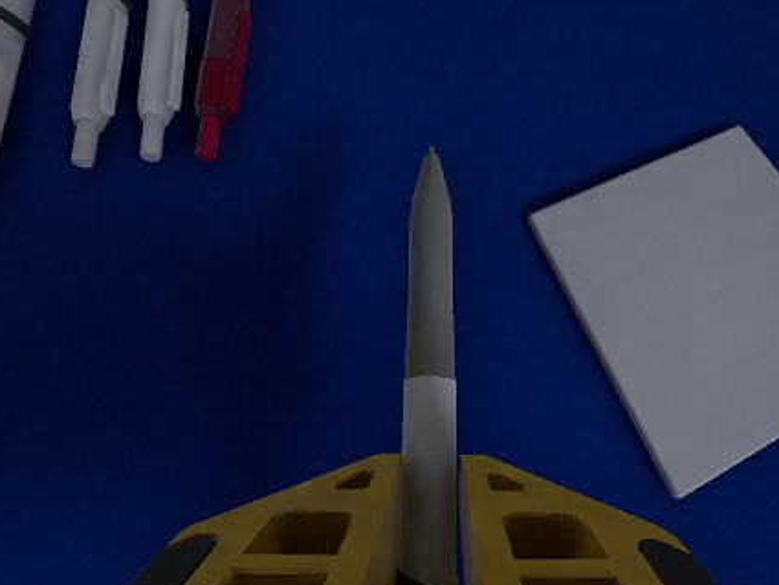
**Question:** Straight-line distance, gripper fingertips to the red pen @ (211, 107)? Tell me briefly.
**Answer:** The gap between the jaw tips and the red pen @ (211, 107) is about 4.6 in.

**Question:** Straight-line distance, gripper fingertips to the white square @ (693, 351)? Tell me briefly.
**Answer:** The gap between the jaw tips and the white square @ (693, 351) is about 3.2 in.

